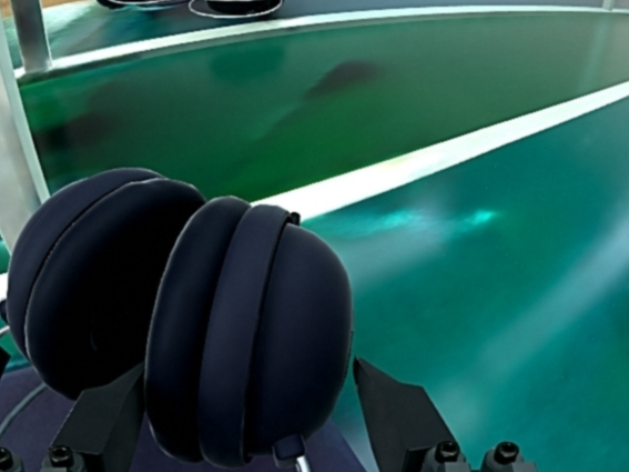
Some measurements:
The spot at (286, 360) farther than the spot at (444, 428) by?
Answer:
around 0.025 m
Taking the headset at (140, 239) as the reference, how far behind it is the spot at (133, 361) in depth?
Answer:
around 0.036 m
Tell me the distance between the headset at (140, 239) and the spot at (133, 361).
Answer:
around 0.069 m
Say the depth of the spot at (233, 443).
Answer:
around 0.123 m
Judging from the image, how far is the spot at (306, 383) from the spot at (286, 360)?
Answer:
around 0.011 m
Estimate the camera's range to the spot at (263, 423).
Answer:
around 0.126 m
How much distance lies between the spot at (83, 272) and the spot at (233, 443), point to point?
Answer:
around 0.070 m
How far does the camera sit from the spot at (306, 383)?
Answer:
around 0.127 m
